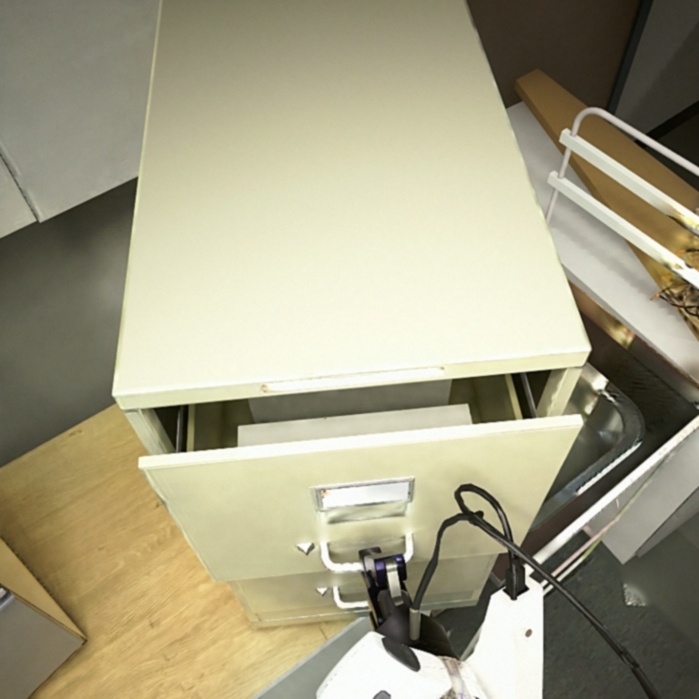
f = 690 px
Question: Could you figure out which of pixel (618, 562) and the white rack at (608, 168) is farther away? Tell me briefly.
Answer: Looks like pixel (618, 562).

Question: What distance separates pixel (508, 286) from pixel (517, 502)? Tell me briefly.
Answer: Around 8.5 in, point to point.

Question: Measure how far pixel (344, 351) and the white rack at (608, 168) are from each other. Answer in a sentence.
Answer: My estimate is 35.3 in.

